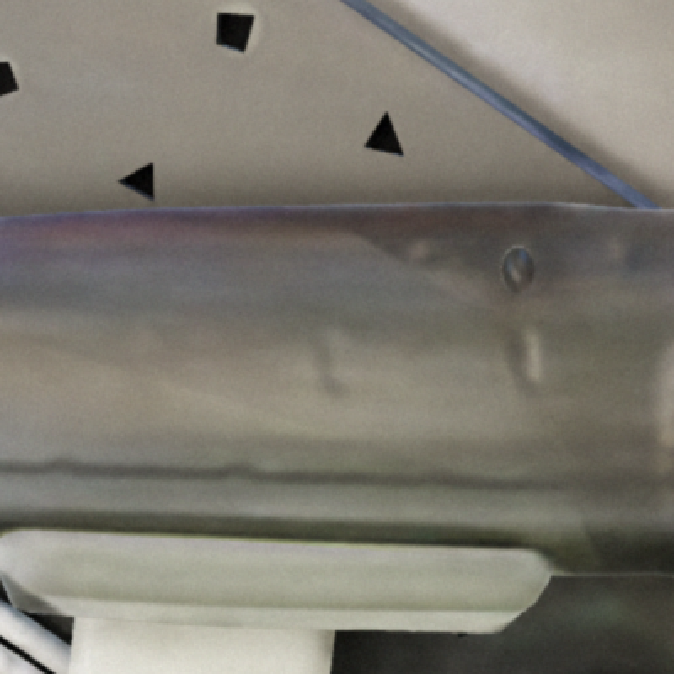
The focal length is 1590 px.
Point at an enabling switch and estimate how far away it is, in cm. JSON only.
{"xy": [76, 390], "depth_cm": 19.0}
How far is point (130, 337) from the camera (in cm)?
18.8
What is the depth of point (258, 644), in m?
0.22
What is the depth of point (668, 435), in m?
0.17
